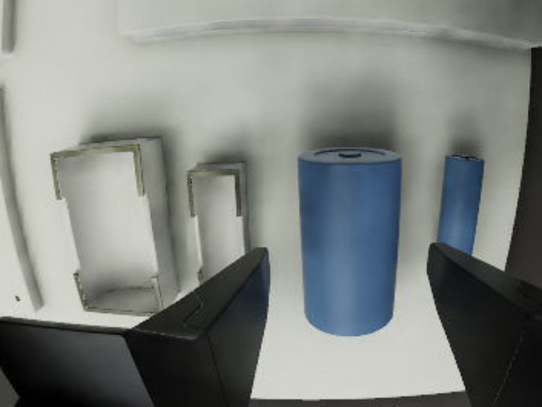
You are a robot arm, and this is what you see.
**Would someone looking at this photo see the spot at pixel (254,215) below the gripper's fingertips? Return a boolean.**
False

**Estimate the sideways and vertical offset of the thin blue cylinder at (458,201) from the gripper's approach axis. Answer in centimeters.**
Right 4.0 cm; up 1.3 cm

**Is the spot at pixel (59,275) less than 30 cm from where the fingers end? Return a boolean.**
True

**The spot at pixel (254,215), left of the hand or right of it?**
Left

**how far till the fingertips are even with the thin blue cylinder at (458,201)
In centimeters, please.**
1.8 cm

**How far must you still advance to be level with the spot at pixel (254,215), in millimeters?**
31 mm

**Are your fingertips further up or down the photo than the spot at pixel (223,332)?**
Up

